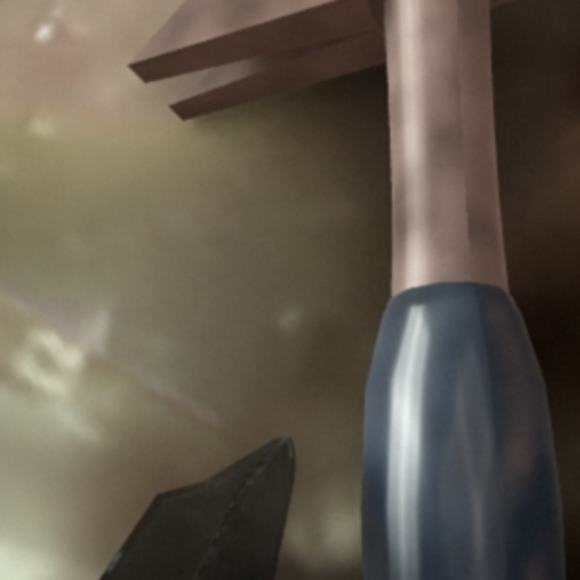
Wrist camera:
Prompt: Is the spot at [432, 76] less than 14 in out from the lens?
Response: yes

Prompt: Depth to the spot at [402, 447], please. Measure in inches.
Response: 4.6

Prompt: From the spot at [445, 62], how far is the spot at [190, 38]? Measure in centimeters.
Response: 5.3

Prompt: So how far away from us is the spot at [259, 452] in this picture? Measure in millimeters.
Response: 122

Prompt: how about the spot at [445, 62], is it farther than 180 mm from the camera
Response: no

